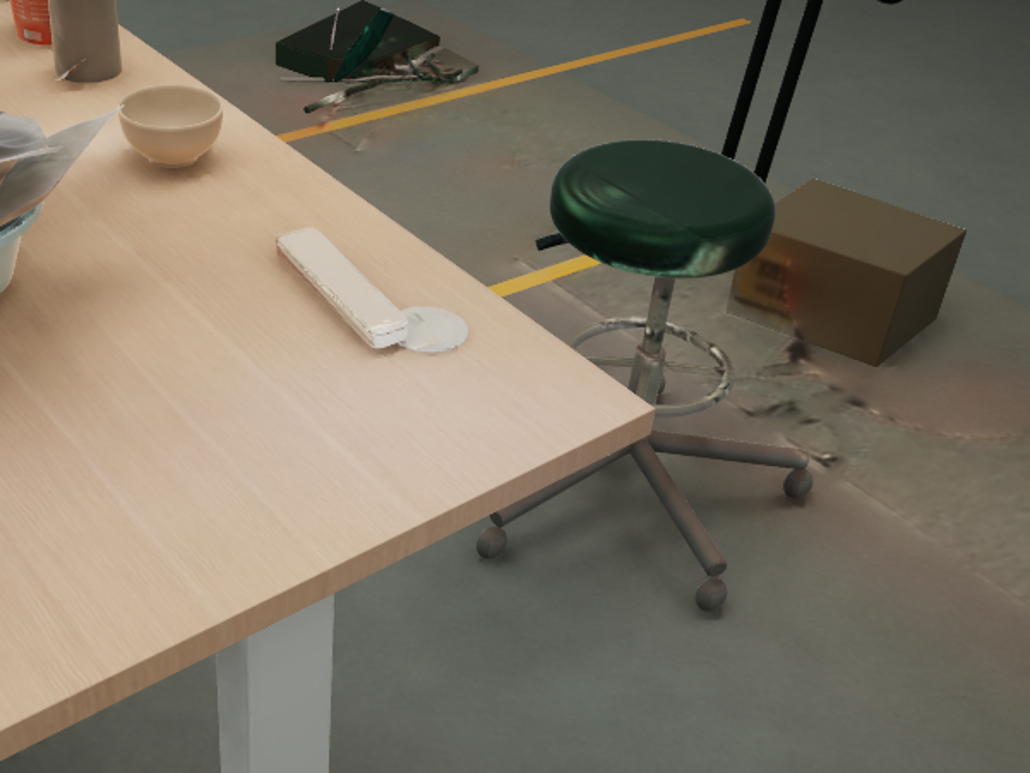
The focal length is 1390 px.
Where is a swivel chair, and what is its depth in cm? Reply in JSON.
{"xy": [655, 201], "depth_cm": 176.2}
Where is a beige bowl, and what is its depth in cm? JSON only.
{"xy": [168, 131], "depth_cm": 129.0}
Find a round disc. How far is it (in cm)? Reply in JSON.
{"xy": [422, 338], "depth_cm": 112.1}
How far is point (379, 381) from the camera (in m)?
1.08
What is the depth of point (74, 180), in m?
1.31
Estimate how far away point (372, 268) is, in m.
1.21
